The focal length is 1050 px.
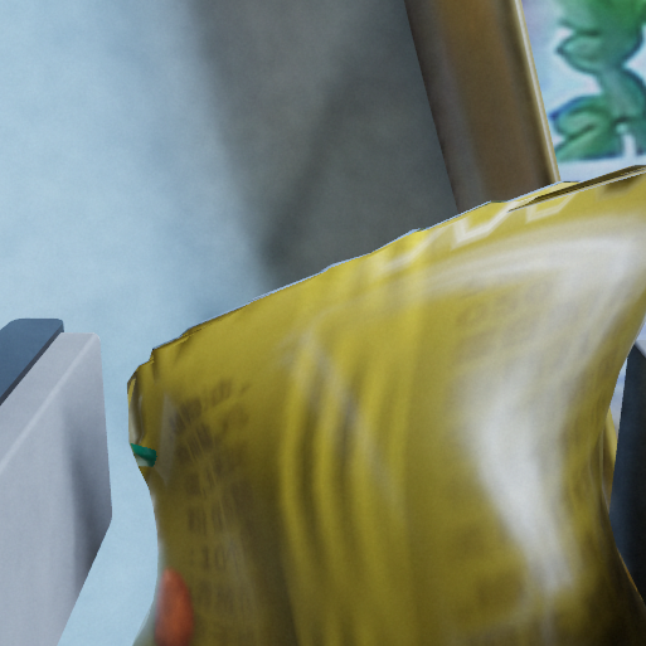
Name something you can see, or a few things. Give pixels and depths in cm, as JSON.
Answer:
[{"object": "yellow snack pouch", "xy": [453, 540], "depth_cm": 6.5}]

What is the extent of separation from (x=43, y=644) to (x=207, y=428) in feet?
0.059

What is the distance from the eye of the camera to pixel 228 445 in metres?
0.070

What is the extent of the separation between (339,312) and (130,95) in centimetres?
9.5

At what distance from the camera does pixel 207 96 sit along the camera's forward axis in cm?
15.8

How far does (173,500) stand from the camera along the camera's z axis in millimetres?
76

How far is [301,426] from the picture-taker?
0.069 metres

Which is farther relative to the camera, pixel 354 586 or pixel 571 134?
pixel 571 134

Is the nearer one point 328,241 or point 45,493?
point 45,493

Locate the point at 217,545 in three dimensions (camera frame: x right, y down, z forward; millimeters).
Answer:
(-7, 16, 72)

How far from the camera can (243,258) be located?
158mm

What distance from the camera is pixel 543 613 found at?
6.4 centimetres

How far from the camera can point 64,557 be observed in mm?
75

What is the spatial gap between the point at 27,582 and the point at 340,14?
0.113 m

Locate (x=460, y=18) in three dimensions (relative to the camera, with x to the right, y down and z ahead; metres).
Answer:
(0.017, -0.038, 0.136)

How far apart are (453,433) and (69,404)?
0.093 feet

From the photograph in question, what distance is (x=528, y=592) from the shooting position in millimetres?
64
